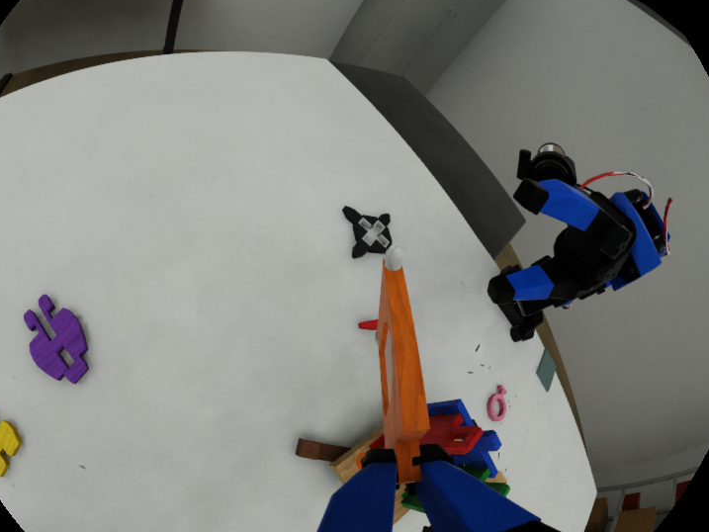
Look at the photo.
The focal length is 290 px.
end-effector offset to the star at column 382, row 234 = Right: 4 centimetres / up: 9 centimetres / forward: 24 centimetres.
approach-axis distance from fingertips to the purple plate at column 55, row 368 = 4 centimetres.
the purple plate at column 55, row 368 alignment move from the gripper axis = Left: 21 centimetres / down: 1 centimetre.
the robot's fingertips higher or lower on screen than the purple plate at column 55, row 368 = Lower.
